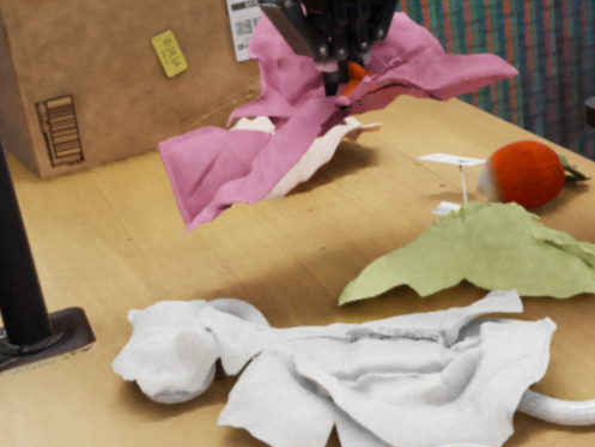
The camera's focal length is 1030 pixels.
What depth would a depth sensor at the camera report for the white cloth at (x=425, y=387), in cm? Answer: 62.0 cm
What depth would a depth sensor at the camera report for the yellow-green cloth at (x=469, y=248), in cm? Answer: 79.6 cm
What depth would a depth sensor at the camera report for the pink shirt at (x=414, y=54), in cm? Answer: 81.2 cm
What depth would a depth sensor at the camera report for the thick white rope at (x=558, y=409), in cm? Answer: 60.9 cm
